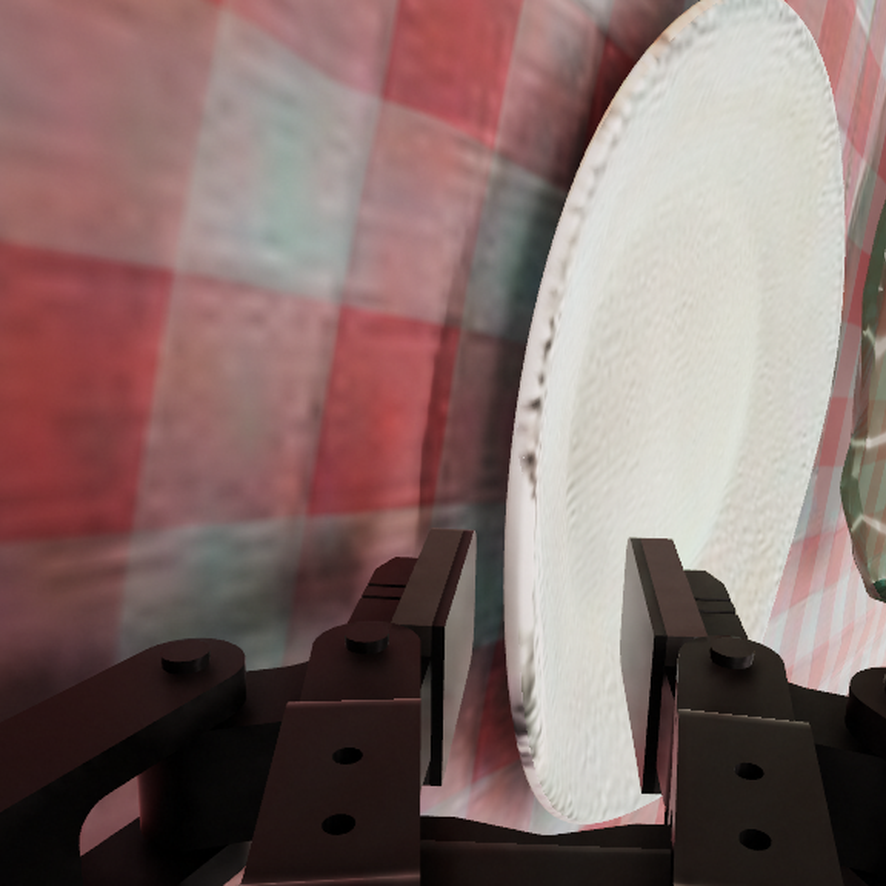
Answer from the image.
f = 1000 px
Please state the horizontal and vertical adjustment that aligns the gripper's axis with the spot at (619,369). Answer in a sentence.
Slide 15 millimetres right and 21 millimetres up.
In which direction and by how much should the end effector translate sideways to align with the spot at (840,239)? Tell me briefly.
Maybe 91 millimetres right.
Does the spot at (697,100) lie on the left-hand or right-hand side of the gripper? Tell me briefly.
Right!
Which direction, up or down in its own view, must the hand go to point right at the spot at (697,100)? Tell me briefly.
Up, in the image.
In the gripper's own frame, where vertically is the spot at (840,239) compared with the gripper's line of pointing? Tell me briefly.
Target offset 43 millimetres up.
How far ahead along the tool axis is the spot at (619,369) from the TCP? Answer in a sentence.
The spot at (619,369) is 82 millimetres ahead.
